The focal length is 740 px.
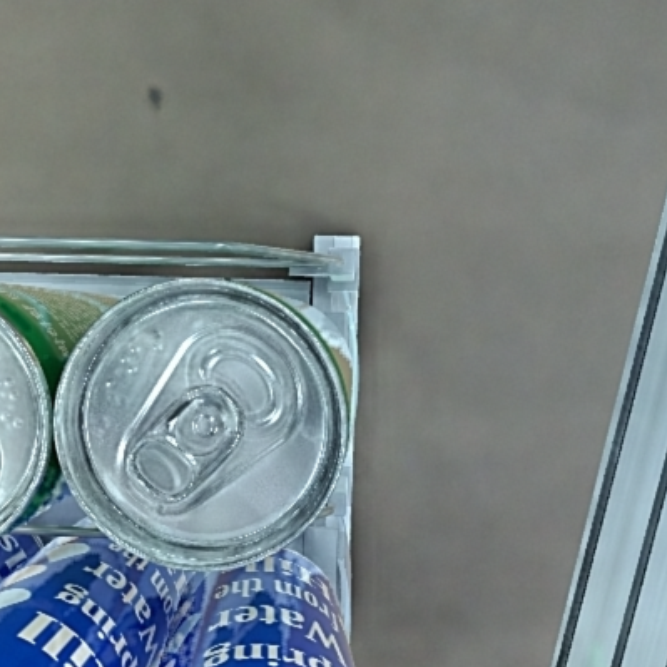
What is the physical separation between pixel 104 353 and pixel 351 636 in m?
0.186

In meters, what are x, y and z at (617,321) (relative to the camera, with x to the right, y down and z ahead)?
(0.102, -0.004, 0.269)

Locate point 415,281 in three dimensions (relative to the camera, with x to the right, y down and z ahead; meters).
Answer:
(0.030, -0.018, 0.271)

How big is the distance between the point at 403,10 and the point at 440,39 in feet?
0.054

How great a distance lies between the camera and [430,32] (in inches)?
10.60

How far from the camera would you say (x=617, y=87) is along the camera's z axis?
0.878 ft

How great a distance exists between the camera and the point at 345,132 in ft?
0.888

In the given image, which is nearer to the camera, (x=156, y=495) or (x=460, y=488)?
(x=156, y=495)

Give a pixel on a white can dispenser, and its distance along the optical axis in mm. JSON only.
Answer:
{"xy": [340, 271], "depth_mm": 228}

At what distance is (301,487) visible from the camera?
0.132 metres

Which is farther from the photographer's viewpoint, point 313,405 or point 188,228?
point 188,228

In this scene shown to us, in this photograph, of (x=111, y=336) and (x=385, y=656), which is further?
(x=385, y=656)

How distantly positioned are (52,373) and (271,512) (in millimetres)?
48

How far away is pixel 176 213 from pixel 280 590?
146 millimetres

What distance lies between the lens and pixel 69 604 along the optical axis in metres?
0.177

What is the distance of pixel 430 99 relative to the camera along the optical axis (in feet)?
0.885

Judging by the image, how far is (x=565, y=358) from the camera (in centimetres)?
27.0

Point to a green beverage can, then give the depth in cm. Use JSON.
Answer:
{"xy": [154, 410], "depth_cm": 13.2}

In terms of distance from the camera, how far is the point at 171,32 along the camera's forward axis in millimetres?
272
